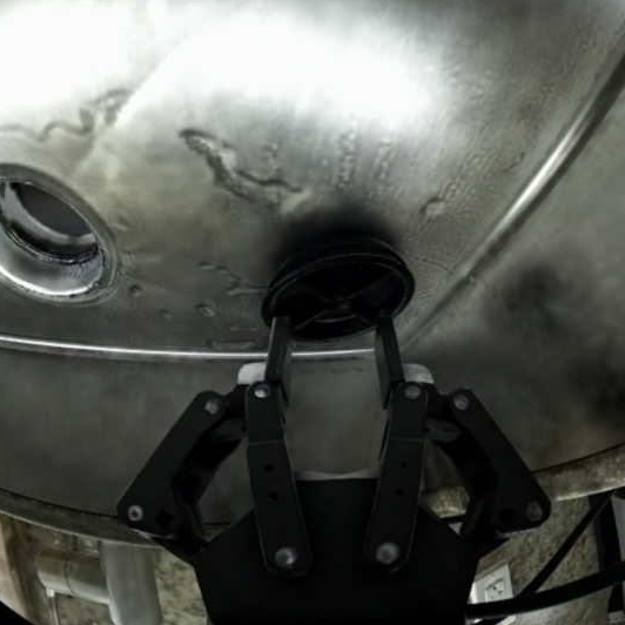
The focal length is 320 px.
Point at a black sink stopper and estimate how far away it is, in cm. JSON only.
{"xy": [334, 282], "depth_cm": 16.9}
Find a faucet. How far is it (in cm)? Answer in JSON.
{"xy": [129, 583], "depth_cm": 13.7}
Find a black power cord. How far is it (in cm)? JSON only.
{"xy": [606, 495], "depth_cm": 10.4}
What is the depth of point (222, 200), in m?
0.13
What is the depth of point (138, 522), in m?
0.06
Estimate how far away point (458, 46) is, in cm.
8.0
